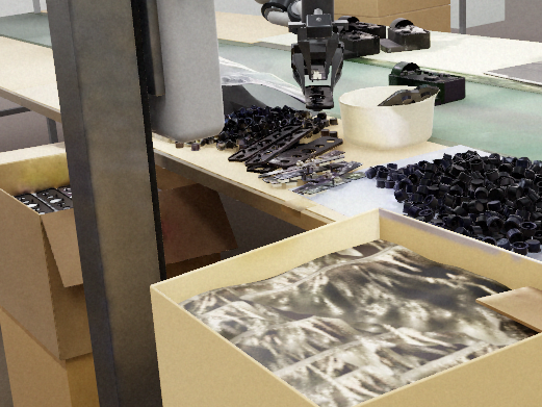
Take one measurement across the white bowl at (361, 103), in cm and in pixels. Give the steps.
Physical span ≈ 16.6 cm
Edge pixels: (341, 117), (432, 117)
Span in the image = 432 - 341 = 91 px
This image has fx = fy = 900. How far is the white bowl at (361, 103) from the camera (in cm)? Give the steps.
Depth = focal length · physical span / span in the image = 900 · 16.6 / 91 = 164.2 cm
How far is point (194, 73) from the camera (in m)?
1.361
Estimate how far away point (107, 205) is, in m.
1.379
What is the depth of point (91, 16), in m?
1.303
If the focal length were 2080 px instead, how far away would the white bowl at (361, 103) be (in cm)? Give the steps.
Depth = focal length · physical span / span in the image = 2080 · 16.6 / 91 = 379.4 cm
